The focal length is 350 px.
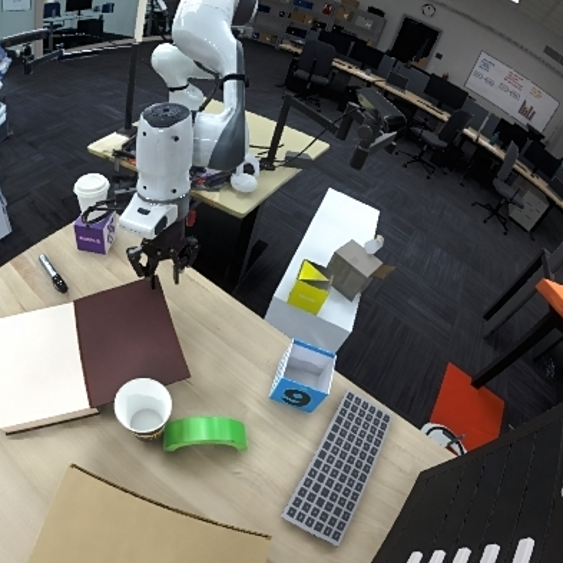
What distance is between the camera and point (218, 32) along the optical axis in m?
0.503

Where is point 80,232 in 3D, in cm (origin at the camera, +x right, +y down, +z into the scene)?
(-47.0, -12.4, 72.2)

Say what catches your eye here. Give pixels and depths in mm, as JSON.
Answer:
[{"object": "paper cup", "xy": [154, 408], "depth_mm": 556}, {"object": "small keyboard", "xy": [353, 441], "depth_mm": 609}, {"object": "yellow grey box", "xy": [315, 294], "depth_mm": 1127}, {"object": "green arch", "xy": [224, 426], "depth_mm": 521}, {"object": "hardcover book", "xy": [40, 351], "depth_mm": 532}, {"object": "carton", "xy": [360, 264], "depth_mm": 1223}]

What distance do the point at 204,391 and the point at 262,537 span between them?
0.297m

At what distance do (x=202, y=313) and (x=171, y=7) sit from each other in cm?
69.1

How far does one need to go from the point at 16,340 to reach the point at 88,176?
0.387m

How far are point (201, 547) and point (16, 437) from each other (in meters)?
0.380

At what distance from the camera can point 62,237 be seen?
2.544ft

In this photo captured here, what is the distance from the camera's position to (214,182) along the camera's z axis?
1.088 meters

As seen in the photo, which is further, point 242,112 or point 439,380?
point 439,380

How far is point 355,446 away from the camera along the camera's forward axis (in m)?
0.604

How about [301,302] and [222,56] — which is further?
[301,302]

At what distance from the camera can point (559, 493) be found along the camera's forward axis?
247 mm

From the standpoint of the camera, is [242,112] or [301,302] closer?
[242,112]

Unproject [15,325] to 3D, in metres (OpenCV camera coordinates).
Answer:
(-0.529, 0.077, 0.545)

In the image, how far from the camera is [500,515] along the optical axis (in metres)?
0.308

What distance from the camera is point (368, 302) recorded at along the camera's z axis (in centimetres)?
221.7

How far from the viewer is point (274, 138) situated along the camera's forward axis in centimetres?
119.2
